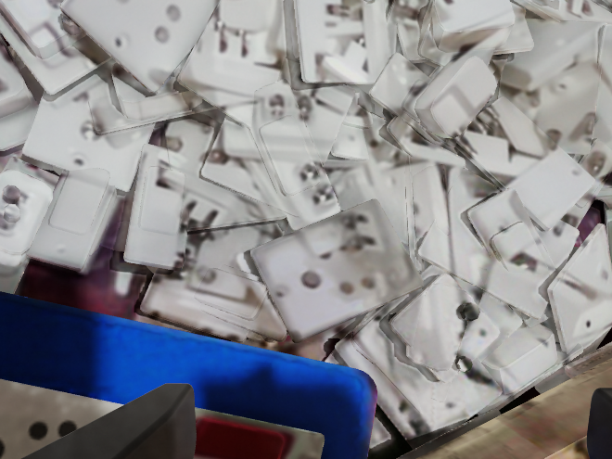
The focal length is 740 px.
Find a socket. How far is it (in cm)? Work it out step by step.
Pixel: (307, 293)
Endpoints: (271, 297), (400, 239)
Span in the image = √((400 - 271)² + (297 - 239)²) = 141 px
Real span ≈ 5.7 cm
Distance = focal length · real span / span in the image = 740 · 5.7 / 141 = 29.9 cm
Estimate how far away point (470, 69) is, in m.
0.30
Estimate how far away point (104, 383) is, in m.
0.25
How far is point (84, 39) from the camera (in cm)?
28.5
